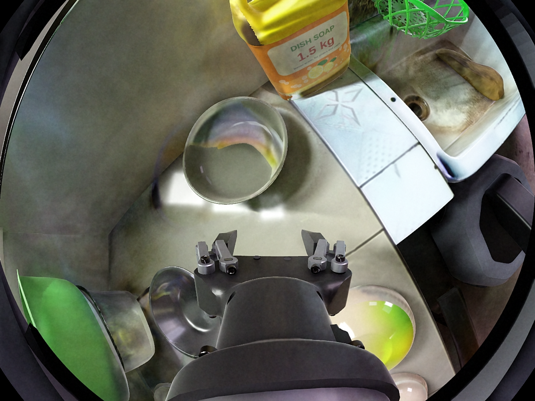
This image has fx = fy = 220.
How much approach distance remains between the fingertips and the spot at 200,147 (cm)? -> 14.5 cm
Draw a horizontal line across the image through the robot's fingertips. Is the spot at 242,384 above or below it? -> below
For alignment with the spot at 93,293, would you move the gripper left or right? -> left
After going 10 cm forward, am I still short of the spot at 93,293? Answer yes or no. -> no
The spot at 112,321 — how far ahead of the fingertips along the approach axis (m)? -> 0.038 m
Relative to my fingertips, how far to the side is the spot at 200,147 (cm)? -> left: 11.6 cm
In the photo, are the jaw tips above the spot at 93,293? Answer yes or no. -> yes
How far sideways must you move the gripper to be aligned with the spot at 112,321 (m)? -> left: 0.304 m
